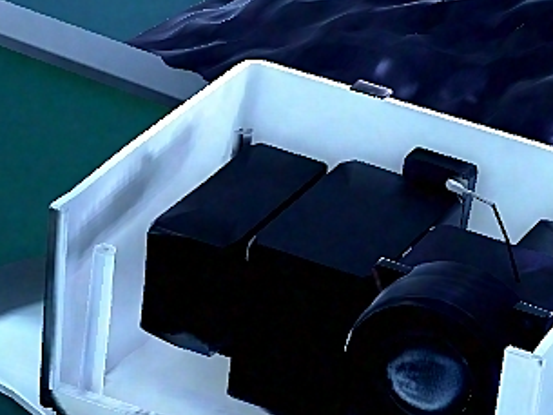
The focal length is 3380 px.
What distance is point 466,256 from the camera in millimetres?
1498

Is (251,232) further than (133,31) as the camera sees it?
No

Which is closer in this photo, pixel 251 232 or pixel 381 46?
pixel 251 232

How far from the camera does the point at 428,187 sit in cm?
156.4

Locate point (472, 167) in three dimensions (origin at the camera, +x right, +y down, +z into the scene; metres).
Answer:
(0.091, -0.019, 1.565)

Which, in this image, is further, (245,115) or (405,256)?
(245,115)

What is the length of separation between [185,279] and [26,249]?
0.19m

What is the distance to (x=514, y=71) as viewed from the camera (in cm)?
181.6

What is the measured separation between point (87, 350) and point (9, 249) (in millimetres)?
177

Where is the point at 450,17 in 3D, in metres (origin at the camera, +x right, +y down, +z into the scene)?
(0.096, -0.105, 1.857)

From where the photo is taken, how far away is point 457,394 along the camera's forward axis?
1.44 m

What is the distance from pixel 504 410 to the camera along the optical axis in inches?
55.58

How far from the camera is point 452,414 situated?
1443mm

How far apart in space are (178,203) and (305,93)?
101 mm

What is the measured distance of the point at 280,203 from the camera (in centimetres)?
154.5

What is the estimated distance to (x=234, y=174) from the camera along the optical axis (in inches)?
61.66

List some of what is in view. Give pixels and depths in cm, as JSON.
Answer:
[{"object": "white housing", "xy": [330, 366], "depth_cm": 149.6}]

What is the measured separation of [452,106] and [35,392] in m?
0.37
